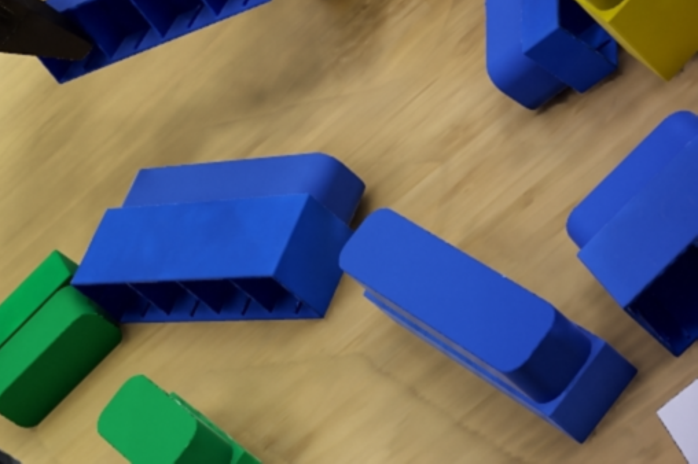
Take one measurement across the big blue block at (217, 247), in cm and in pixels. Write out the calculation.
Actual size ≈ 6.5 cm
Endpoints: (216, 162), (219, 320)
Size in pixels = √((219 − 216)² + (320 − 162)²) = 158 px
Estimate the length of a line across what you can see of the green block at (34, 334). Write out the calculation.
Actual size ≈ 4.8 cm
Endpoints: (2, 302), (81, 381)
Size in pixels = √((81 − 2)² + (381 − 302)²) = 112 px
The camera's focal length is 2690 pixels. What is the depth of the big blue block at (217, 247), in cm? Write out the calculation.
Distance = focal length × actual size ÷ size in pixels = 2690 × 6.5 ÷ 158 = 110.7 cm
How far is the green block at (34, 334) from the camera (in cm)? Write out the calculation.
Distance = focal length × actual size ÷ size in pixels = 2690 × 4.8 ÷ 112 = 115.3 cm
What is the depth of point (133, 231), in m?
1.103
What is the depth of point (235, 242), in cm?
104.6
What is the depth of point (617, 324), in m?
0.916
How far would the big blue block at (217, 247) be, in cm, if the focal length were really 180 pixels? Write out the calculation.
Distance = focal length × actual size ÷ size in pixels = 180 × 6.5 ÷ 158 = 7.4 cm
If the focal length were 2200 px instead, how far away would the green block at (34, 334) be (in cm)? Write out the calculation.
Distance = focal length × actual size ÷ size in pixels = 2200 × 4.8 ÷ 112 = 94.3 cm
